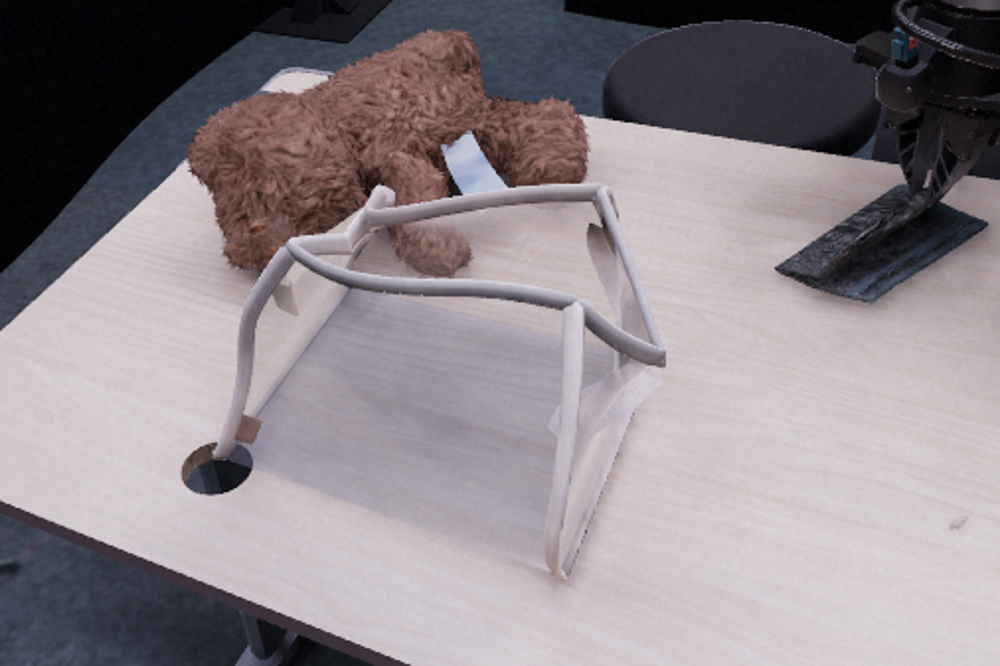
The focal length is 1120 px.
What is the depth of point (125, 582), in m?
1.467
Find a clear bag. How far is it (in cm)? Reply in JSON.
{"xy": [495, 356], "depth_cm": 57.5}
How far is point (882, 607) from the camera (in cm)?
62.0
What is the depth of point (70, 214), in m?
2.160
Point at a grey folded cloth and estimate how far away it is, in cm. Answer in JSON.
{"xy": [914, 242], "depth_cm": 84.4}
